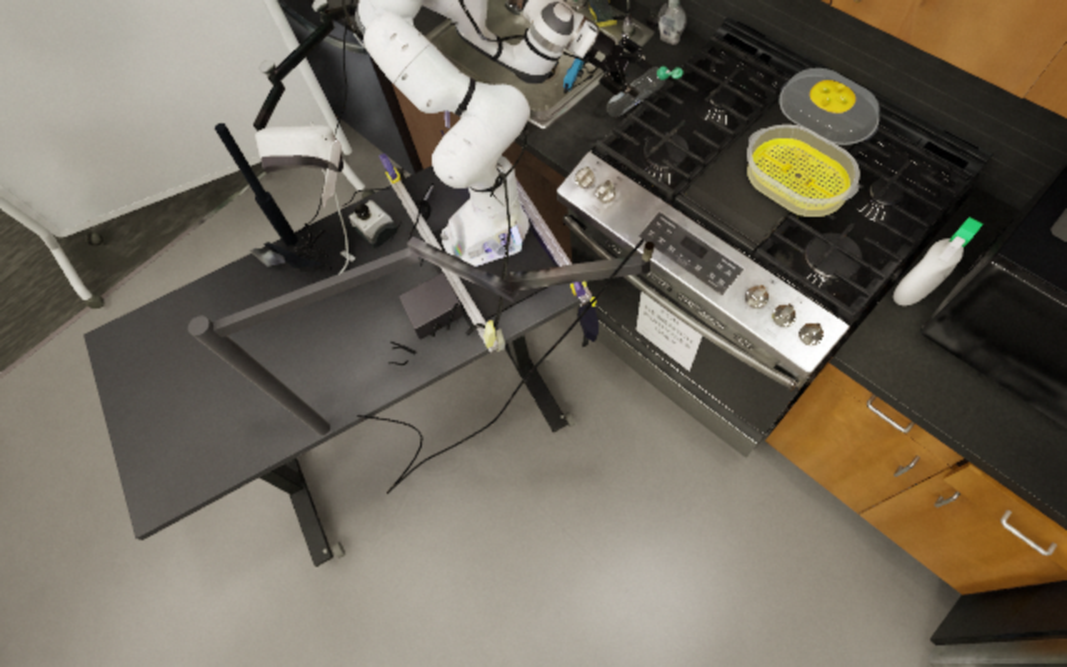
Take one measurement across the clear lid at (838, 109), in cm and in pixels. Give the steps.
Real size ≈ 24.9 cm
Opposite edges: (785, 81), (877, 130)
Size in pixels = √((877 - 785)² + (130 - 81)²) = 104 px
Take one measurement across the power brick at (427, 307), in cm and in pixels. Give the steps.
Real size ≈ 12.2 cm
Opposite edges: (408, 318), (454, 293)
Size in pixels = √((454 - 408)² + (318 - 293)²) = 52 px
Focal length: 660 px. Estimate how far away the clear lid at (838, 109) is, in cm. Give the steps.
Distance = focal length × real size / size in pixels = 660 × 24.9 / 104 = 158.0 cm
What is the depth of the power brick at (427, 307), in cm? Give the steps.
Distance = focal length × real size / size in pixels = 660 × 12.2 / 52 = 154.8 cm
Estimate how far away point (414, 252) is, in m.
1.054
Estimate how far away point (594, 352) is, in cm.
246.5
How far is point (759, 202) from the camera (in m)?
1.548
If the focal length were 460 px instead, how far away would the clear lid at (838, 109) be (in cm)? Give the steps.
Distance = focal length × real size / size in pixels = 460 × 24.9 / 104 = 110.1 cm
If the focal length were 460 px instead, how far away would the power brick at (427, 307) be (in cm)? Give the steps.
Distance = focal length × real size / size in pixels = 460 × 12.2 / 52 = 107.9 cm
